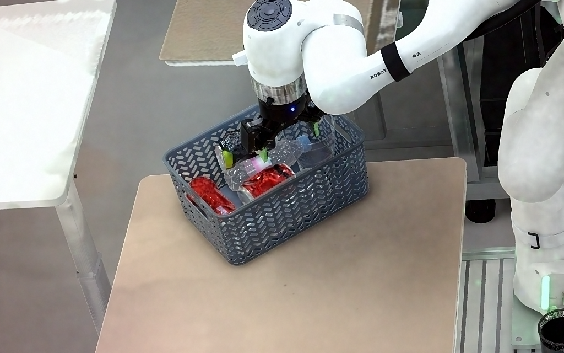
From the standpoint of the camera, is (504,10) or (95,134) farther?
(95,134)

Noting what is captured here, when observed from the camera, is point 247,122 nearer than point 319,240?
Yes

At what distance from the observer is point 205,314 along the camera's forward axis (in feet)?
10.22

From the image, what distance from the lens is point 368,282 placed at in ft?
10.18

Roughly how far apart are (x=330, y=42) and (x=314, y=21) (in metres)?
0.04

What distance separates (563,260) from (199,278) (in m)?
0.62

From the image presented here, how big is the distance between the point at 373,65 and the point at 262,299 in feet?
1.91

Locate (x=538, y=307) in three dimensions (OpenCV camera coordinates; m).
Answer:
(0.433, 0.220, 3.128)

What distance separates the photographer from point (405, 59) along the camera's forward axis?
269.3cm

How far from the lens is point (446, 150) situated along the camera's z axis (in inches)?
182.90

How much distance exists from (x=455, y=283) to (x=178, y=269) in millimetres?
488

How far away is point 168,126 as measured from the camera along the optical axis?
4923mm

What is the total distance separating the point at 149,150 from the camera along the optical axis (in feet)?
15.94

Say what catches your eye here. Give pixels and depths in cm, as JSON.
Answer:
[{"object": "blue-grey basket", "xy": [350, 189], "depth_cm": 328.2}]

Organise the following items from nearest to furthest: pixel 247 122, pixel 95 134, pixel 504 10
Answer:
pixel 504 10 → pixel 247 122 → pixel 95 134

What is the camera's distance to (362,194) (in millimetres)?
3254

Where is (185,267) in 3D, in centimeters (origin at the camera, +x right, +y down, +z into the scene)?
(-16.7, 15.7, 321.1)

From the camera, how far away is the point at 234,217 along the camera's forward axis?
3.11 m
